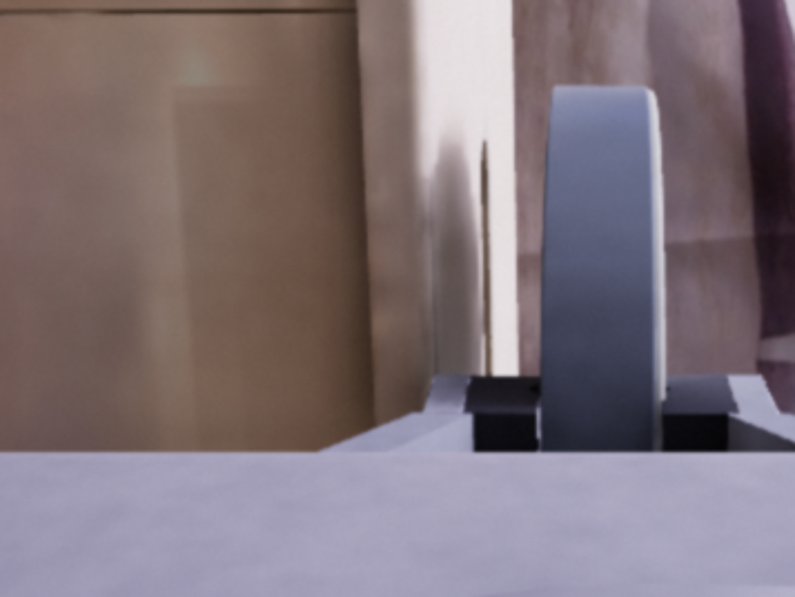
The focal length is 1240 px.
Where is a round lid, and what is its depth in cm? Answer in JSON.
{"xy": [613, 377], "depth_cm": 15.8}
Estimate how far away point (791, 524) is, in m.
0.10
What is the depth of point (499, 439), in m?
0.15
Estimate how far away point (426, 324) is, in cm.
17.8
